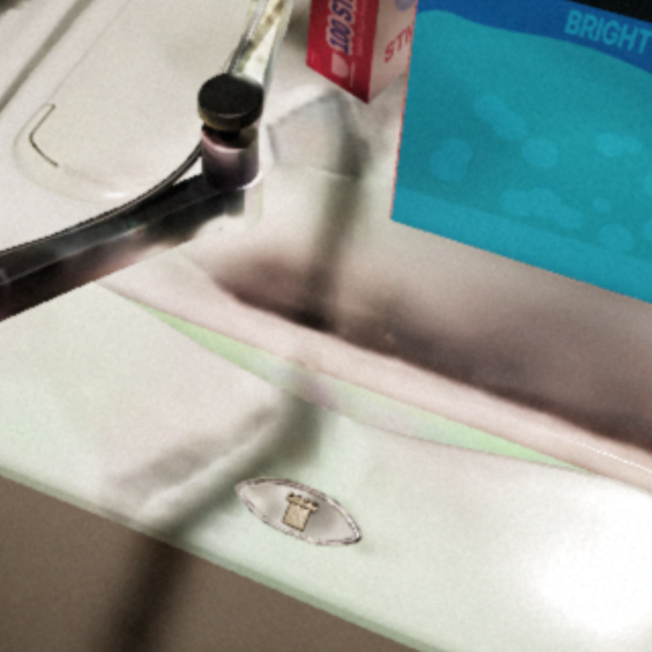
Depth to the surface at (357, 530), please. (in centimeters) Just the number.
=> 184
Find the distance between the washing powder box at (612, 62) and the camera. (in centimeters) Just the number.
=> 177
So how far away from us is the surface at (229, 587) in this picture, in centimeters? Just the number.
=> 188
